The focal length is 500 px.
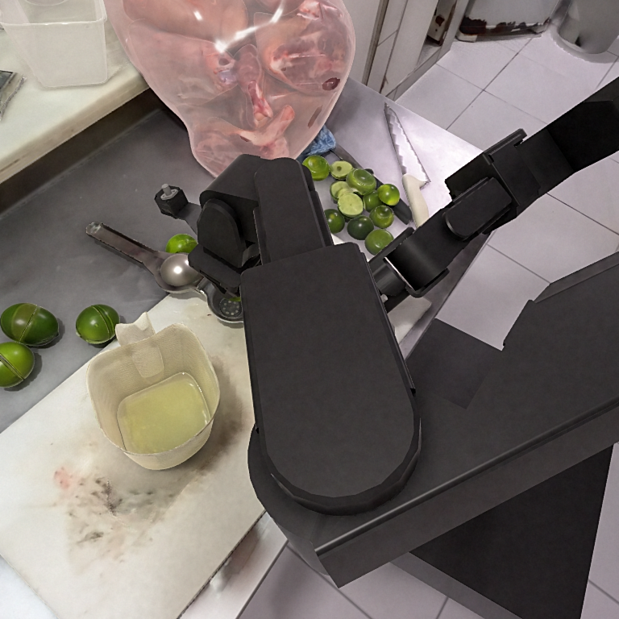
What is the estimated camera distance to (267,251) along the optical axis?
372mm

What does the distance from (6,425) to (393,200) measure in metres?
0.632

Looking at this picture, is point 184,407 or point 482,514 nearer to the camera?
point 184,407

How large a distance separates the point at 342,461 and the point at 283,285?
0.397 ft

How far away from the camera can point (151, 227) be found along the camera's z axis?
767 millimetres

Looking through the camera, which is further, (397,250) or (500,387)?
(397,250)

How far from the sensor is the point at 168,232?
76.6cm

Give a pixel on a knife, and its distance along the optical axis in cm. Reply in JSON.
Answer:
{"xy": [412, 180], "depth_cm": 86.2}

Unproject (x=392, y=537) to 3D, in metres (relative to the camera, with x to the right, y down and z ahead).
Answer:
(0.041, 0.113, 0.249)

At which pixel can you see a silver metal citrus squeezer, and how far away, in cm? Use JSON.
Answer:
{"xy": [175, 276], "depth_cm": 66.5}

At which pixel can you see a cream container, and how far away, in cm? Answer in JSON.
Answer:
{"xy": [143, 390], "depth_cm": 60.7}

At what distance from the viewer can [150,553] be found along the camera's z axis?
1.749 ft

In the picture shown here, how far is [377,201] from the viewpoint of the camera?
0.824 meters

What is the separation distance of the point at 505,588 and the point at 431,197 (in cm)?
86.3

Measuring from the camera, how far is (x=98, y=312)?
634 mm

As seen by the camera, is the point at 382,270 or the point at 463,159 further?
the point at 463,159

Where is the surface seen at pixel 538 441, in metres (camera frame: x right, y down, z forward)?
(0.111, 0.064, 0.243)

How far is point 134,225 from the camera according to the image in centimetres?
76.6

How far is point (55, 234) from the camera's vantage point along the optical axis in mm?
740
